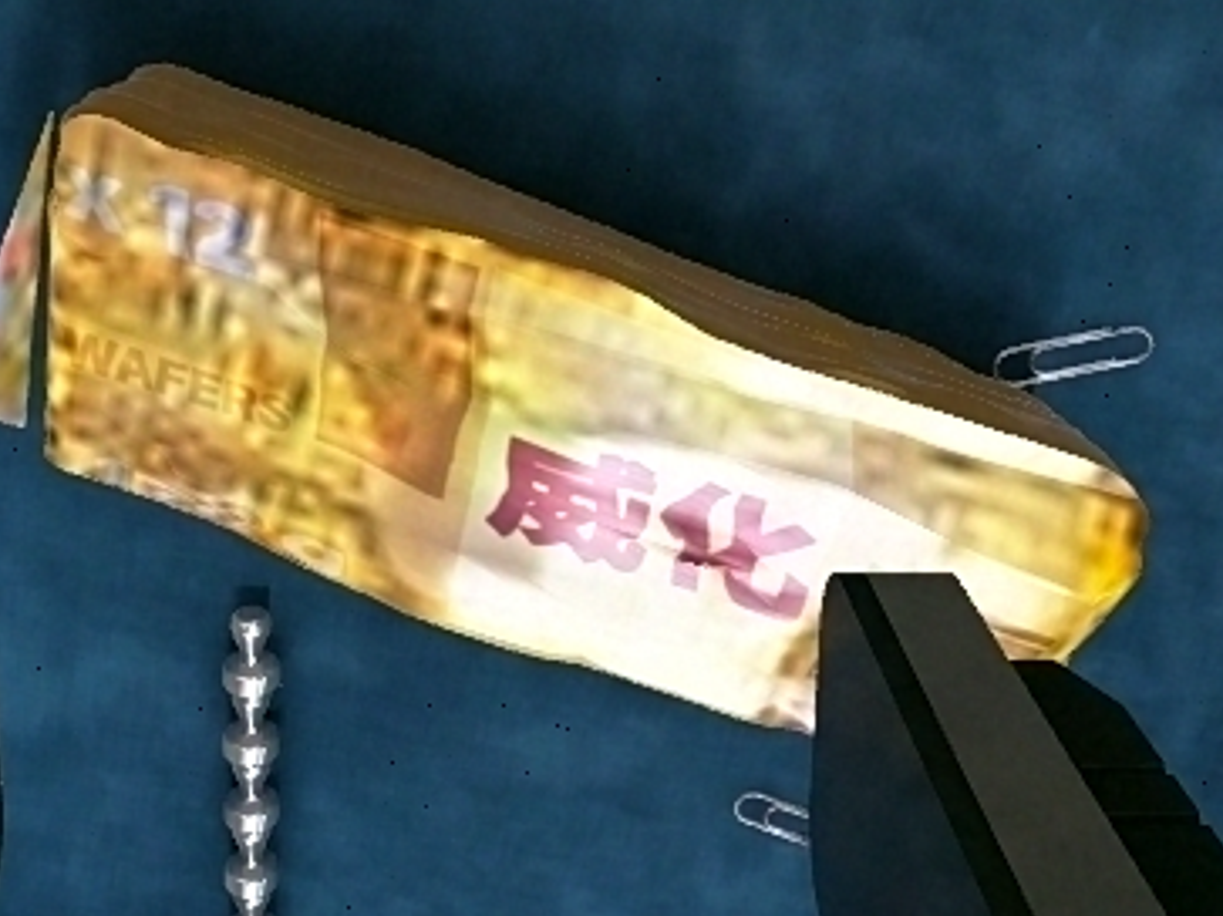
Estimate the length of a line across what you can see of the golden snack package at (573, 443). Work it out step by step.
True span ≈ 16.6 cm
Opposite edges: (51, 243), (1084, 639)
Span in the image = √((1084 - 51)² + (639 - 243)²) = 1106 px
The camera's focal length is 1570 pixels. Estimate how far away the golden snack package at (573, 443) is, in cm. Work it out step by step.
Depth = focal length × true span / span in the image = 1570 × 16.6 / 1106 = 23.6 cm
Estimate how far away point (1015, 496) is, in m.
0.24
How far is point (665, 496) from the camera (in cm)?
23.7
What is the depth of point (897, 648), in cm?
7.9
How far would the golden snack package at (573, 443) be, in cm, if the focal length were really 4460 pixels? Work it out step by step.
Depth = focal length × true span / span in the image = 4460 × 16.6 / 1106 = 66.9 cm
